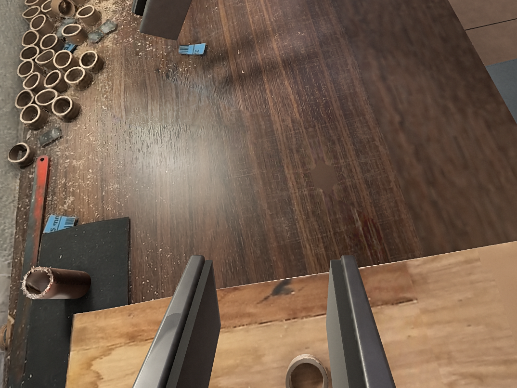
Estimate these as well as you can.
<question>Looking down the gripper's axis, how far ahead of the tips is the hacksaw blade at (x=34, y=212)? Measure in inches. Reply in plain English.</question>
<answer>Something like 6.8 inches.</answer>
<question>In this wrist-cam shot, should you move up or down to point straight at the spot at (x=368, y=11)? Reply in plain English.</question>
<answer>Should be up.</answer>
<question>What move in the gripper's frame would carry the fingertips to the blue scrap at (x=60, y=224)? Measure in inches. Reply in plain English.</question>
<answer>The hand-frame displacement from the fingertips to the blue scrap at (x=60, y=224) is 7.7 inches to the left, 3.9 inches down and 6.5 inches forward.</answer>
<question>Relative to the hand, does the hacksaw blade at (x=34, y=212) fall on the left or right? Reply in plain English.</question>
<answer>Pretty sure it's left.</answer>
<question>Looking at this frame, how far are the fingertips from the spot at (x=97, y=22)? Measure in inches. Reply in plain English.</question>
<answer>About 15.7 inches from the spot at (x=97, y=22).</answer>
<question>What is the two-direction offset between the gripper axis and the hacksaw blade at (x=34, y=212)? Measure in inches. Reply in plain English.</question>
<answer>The gripper should go 8.7 inches to the left and 3.7 inches down.</answer>
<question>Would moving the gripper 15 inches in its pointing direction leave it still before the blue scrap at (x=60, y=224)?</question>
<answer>No</answer>
